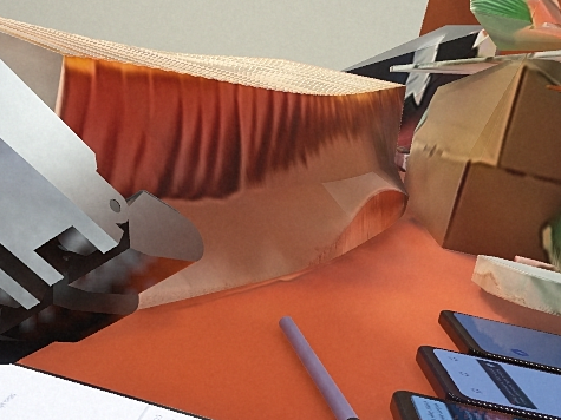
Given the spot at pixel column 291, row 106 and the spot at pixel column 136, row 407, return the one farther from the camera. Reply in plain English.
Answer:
The spot at pixel column 291, row 106, by depth.
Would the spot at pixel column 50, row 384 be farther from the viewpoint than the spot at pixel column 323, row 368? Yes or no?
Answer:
No
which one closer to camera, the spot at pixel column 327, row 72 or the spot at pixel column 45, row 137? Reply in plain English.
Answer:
The spot at pixel column 45, row 137 sits closer.
